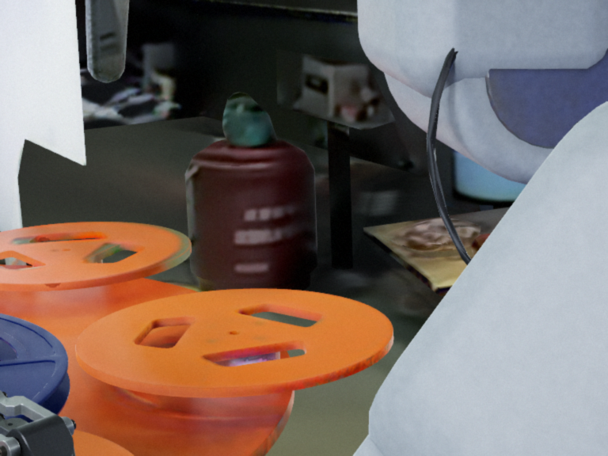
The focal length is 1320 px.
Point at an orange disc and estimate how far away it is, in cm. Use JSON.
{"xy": [62, 257], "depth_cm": 145.3}
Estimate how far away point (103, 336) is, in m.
1.173
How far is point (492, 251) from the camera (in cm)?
46.1
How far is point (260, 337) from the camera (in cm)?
115.5
